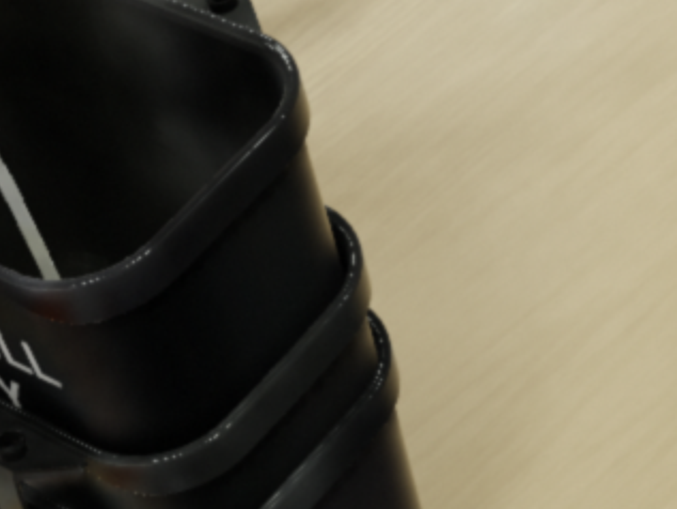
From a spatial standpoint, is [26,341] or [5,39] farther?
[5,39]

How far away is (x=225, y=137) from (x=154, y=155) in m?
0.049

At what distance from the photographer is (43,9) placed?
3.874 ft

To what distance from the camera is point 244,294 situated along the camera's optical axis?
1.092 meters

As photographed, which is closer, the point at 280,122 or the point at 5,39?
the point at 280,122

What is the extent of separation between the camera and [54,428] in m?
1.112

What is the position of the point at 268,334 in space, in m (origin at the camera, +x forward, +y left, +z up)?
(1.109, 0.023, -0.026)

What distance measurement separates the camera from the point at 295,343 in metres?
1.123

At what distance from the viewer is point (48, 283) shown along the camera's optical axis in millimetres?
1041

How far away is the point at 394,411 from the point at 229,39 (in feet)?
0.513

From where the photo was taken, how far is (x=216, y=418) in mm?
1103

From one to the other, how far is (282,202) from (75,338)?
0.083 m

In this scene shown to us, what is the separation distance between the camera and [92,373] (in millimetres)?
1073

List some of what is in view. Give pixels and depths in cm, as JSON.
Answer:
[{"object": "landfill bin", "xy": [282, 435], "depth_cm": 112.9}]

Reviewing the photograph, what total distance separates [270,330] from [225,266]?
0.039m

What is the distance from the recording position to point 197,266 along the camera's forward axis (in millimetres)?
1068

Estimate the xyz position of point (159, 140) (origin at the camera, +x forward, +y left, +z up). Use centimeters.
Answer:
(118.8, 6.3, 4.0)

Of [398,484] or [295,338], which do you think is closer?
[295,338]
